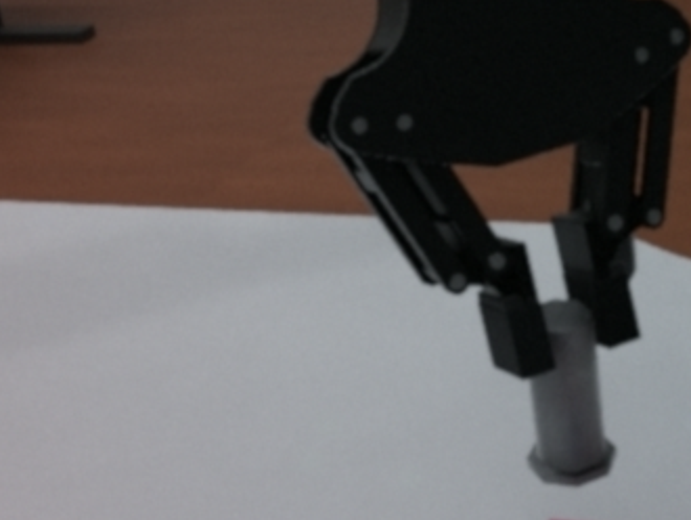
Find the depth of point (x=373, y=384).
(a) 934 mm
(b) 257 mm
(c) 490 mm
(c)

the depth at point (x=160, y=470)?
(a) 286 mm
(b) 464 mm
(b)

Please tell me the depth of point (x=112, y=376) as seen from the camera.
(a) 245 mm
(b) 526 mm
(b)

